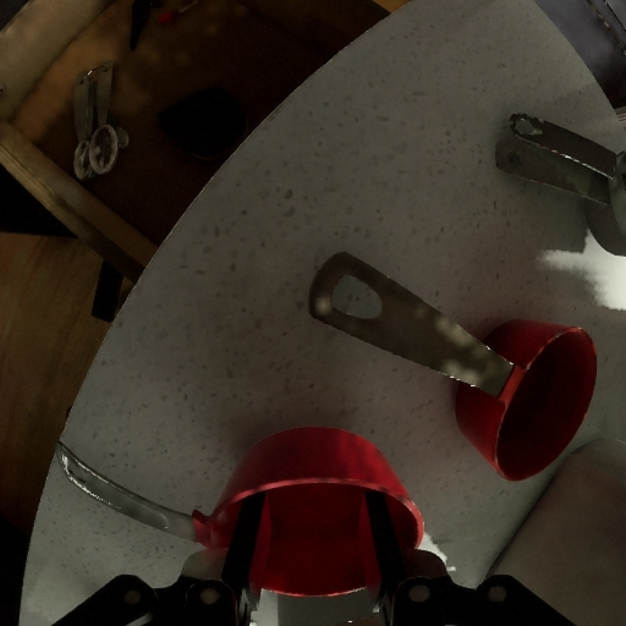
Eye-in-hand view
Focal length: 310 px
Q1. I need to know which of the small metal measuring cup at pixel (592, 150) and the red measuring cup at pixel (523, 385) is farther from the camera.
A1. the red measuring cup

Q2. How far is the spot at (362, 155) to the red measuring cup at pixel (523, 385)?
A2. approximately 0.140 metres

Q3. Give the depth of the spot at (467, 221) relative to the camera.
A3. approximately 0.118 metres

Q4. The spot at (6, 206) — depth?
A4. approximately 0.274 metres

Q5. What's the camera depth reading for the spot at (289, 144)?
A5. approximately 0.101 metres

